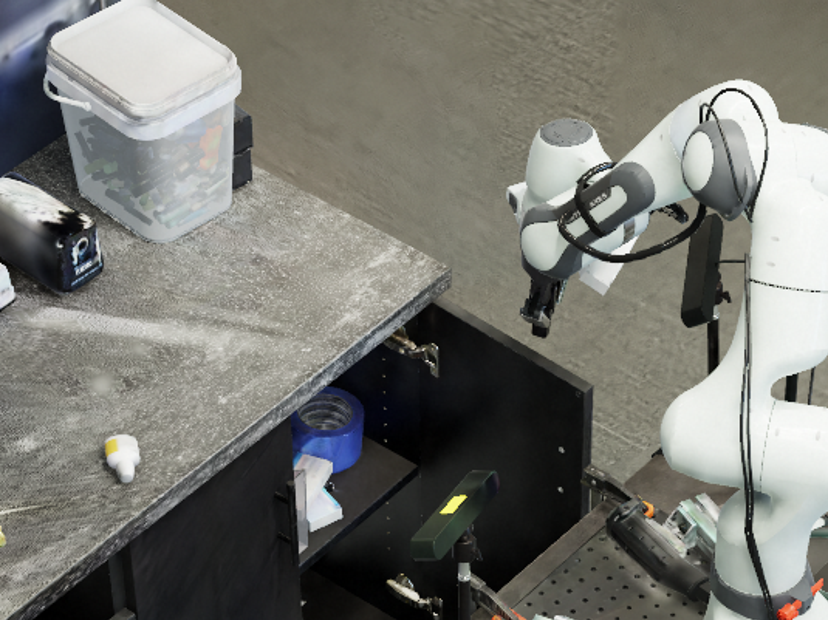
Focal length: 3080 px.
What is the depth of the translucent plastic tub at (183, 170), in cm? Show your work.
Physical span ≈ 22.9 cm
Edge pixels: (69, 147), (231, 156)
Apparent span = sqrt((231 - 69)^2 + (156 - 147)^2) = 162 px
Distance from the camera = focal length * physical span / apparent span = 3080 * 22.9 / 162 = 435.4 cm
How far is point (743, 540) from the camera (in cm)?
364.7
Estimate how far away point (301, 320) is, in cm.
419.3
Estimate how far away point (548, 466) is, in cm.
430.3
